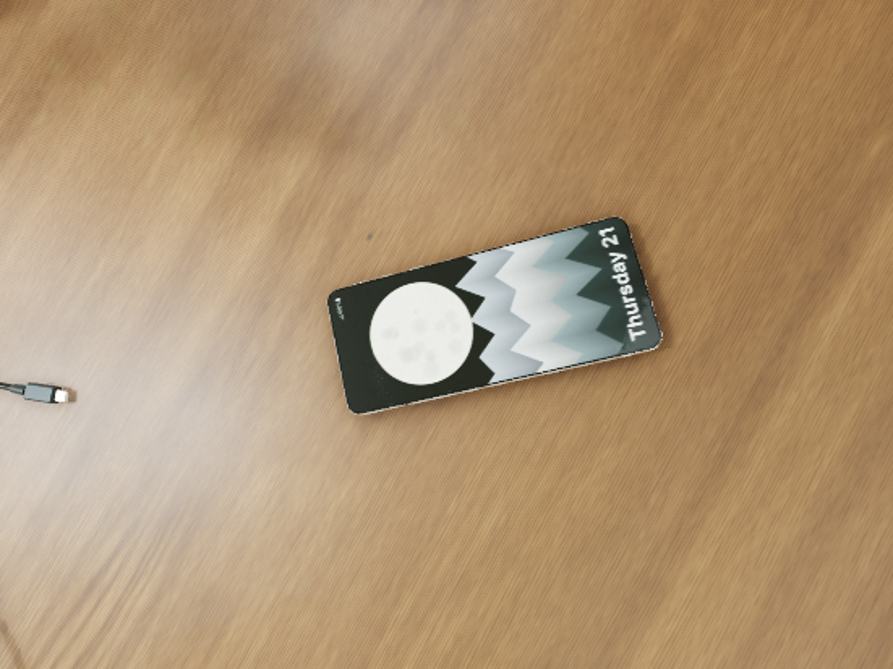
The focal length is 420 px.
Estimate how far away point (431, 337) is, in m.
0.22
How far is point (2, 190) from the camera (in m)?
0.29
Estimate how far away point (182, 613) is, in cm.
23.5
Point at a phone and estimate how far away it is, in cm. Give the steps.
Position in the image: (527, 305)
Edge pixels: (335, 350), (644, 281)
Apparent span = √((644 − 335)² + (350 − 281)²) = 317 px
Actual span ≈ 16.4 cm
Distance from the camera = focal length × actual span / apparent span = 420 × 16.4 / 317 = 21.7 cm
